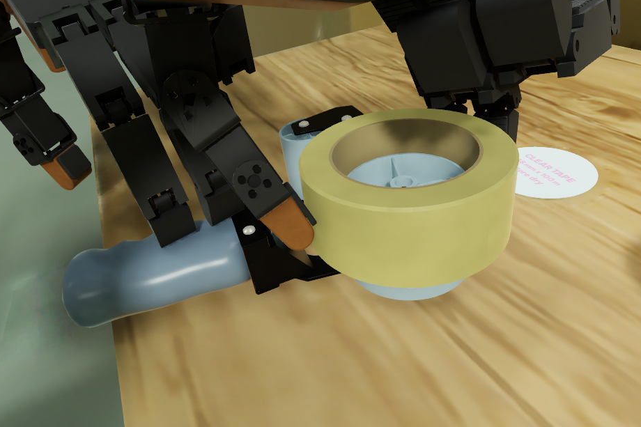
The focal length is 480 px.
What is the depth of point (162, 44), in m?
0.193
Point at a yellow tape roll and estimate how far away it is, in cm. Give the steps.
Position in the image: (345, 228)
Opposite edges: (303, 198), (514, 198)
Span in the image = 514 - 303 = 211 px
Real span ≈ 10.2 cm
Depth = focal length · real span / span in the image = 480 · 10.2 / 211 = 23.2 cm
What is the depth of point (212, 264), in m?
0.282
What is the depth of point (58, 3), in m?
0.284
